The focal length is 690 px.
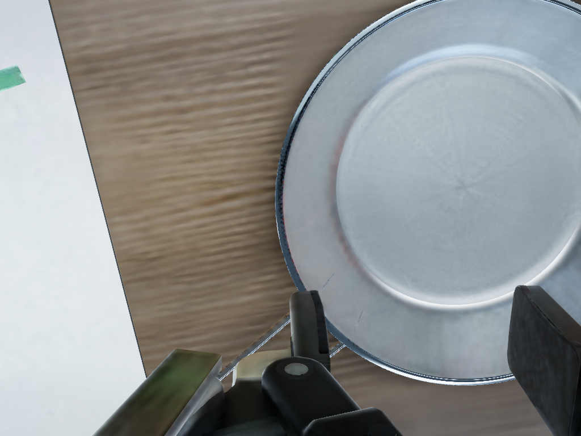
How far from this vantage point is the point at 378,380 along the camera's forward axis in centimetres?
27.3

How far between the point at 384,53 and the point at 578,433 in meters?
0.14

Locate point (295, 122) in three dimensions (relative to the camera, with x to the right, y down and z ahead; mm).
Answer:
(2, -31, 221)

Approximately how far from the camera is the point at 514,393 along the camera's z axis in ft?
0.90

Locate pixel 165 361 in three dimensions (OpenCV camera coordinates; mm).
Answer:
(-21, 25, 117)

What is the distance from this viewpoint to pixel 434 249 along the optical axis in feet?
0.84

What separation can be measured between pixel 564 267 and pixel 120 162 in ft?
0.55

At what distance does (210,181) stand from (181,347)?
0.07 metres

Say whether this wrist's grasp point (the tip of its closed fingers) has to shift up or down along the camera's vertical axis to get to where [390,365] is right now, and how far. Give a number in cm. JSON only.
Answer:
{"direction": "down", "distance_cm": 2.7}

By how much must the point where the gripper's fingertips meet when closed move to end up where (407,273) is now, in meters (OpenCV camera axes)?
(0.014, -0.004, 0.090)

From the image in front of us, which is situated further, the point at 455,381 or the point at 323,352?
the point at 455,381

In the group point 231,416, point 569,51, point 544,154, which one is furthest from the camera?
point 544,154

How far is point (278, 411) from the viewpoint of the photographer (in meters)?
0.11

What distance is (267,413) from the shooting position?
0.12m

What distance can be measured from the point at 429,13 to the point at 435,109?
0.04 metres

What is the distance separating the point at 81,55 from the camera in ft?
0.78

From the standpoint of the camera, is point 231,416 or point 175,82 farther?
point 175,82

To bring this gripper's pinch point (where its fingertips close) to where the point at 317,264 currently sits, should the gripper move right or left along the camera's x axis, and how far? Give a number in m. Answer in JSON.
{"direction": "left", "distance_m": 0.021}

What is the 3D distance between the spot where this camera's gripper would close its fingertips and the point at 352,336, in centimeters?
7.5

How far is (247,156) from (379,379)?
0.339 feet

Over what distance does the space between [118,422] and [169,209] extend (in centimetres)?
15.9

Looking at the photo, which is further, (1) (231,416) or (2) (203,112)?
(2) (203,112)

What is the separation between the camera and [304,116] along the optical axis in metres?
0.22

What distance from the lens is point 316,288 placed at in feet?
0.79

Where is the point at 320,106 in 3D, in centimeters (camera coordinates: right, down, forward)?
(1.0, -3.7, 22.6)

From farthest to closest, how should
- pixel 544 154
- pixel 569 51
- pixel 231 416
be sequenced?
pixel 544 154, pixel 569 51, pixel 231 416

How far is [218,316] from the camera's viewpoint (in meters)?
0.27
